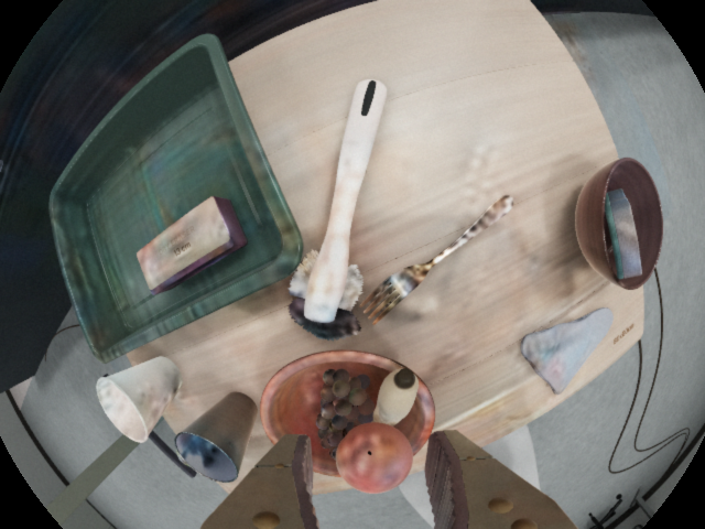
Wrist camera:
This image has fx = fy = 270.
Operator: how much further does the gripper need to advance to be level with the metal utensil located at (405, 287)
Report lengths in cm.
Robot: 15.4cm.
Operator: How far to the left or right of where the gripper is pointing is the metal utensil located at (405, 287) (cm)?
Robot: 4.5cm to the right.
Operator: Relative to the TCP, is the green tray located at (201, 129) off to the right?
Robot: No.
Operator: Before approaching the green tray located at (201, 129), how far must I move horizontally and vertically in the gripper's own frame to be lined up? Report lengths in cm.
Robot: 18.2cm to the left, 25.1cm up.
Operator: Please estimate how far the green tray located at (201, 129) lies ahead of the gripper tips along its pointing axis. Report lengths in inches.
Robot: 5.2in.
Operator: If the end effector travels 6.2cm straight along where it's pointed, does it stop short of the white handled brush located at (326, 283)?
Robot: Yes.
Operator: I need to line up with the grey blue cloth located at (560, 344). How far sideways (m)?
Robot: 0.250m to the right.
